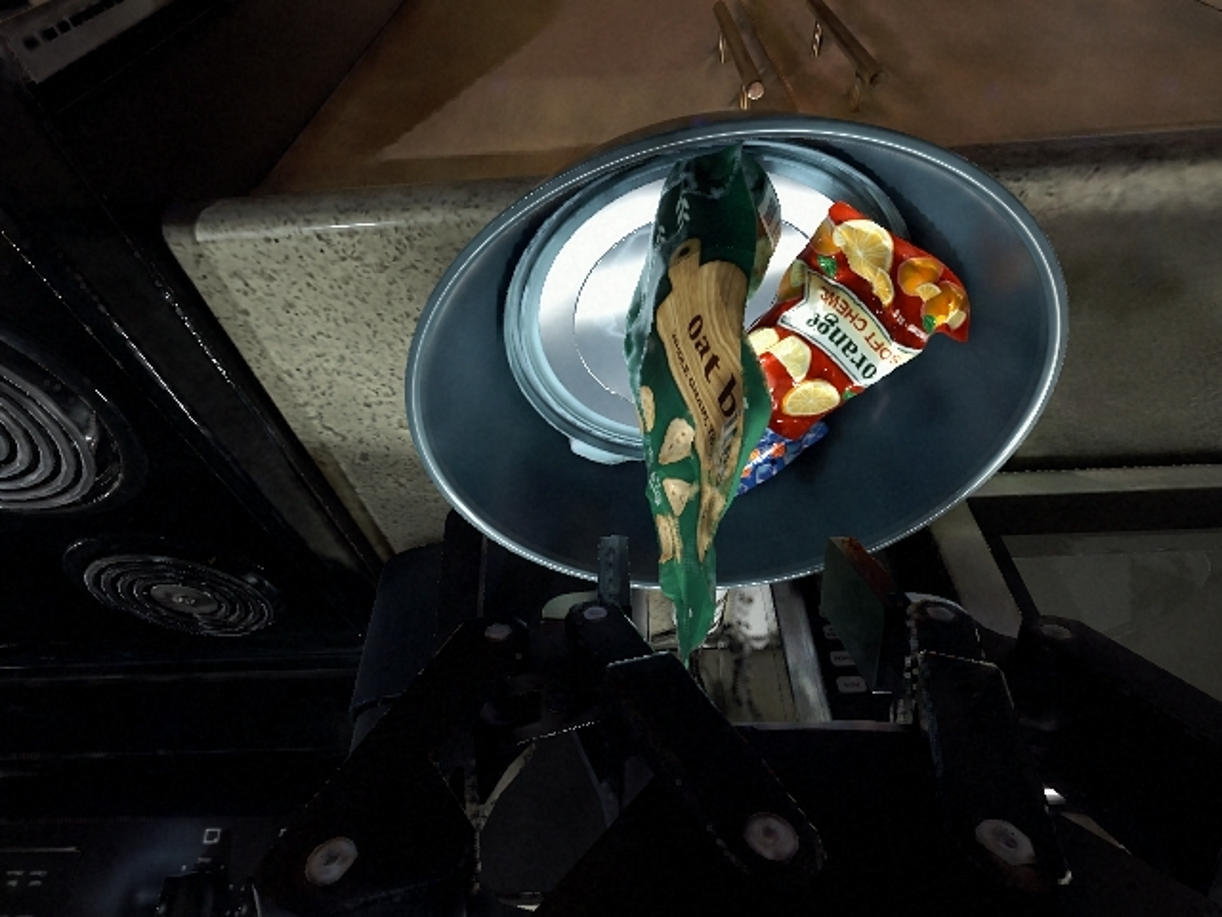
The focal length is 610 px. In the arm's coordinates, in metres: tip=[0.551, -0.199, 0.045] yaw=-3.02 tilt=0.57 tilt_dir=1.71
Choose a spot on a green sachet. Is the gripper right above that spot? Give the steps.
Green sachet: at (697, 247)
Where the gripper would land: (714, 515)
Gap right in the image ≈ 0.002 m
Gap up in the image ≈ 0.029 m
Image right, in the arm's axes = (cos(yaw), sin(yaw)) = (cos(-3.02), sin(-3.02)) = (-0.993, -0.121)
Image up, in the arm's axes = (-sin(yaw), cos(yaw)) = (0.121, -0.993)
Move = gap right × image right + gap up × image up = 0.002 × (-0.993, -0.121) + 0.029 × (0.121, -0.993) = (0.002, -0.029) m
Target = tip + move = (0.551, -0.199) + (0.002, -0.029) = (0.553, -0.228) m
Distance to move = √(0.002² + (-0.029)²) = 0.029 m
Lined up (within 0.02 m)? 0.029 ≥ 0.02, so no
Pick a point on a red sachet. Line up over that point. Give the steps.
Red sachet: at (833, 300)
Where the gripper would land: (714, 515)
Gap right in the image ≈ 0.086 m
Gap up in the image ≈ -0.039 m (measured parallel to the ground, though from here the point appears above the landing spot)
Image right, in the arm's axes = (cos(yaw), sin(yaw)) = (cos(-3.02), sin(-3.02)) = (-0.993, -0.121)
Image up, in the arm's axes = (-sin(yaw), cos(yaw)) = (0.121, -0.993)
Move = gap right × image right + gap up × image up = 0.086 × (-0.993, -0.121) + (-0.039) × (0.121, -0.993) = (-0.090, 0.028) m
Target = tip + move = (0.551, -0.199) + (-0.090, 0.028) = (0.461, -0.171) m
Distance to move = √((-0.090)² + 0.028²) = 0.094 m
Lined up to begin with (within 0.02 m)? 0.094 ≥ 0.02, so no
